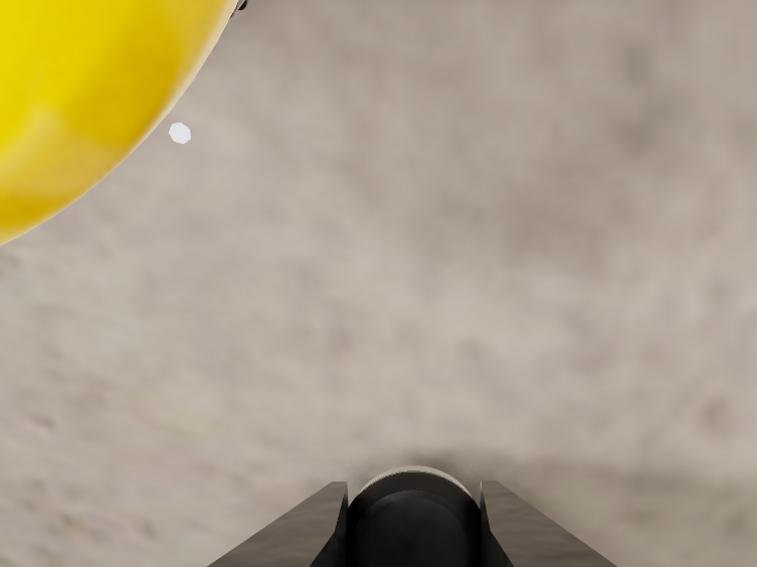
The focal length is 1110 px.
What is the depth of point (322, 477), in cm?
12.8
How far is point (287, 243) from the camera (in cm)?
11.0
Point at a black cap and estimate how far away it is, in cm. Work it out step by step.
Position in the image: (426, 562)
Opposite edges: (345, 542), (481, 542)
Size in pixels = 481 - 345 = 136 px
Physical size ≈ 1.3 cm
Depth = focal length × physical size / size in pixels = 1110 × 1.3 / 136 = 10.6 cm
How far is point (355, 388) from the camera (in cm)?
12.0
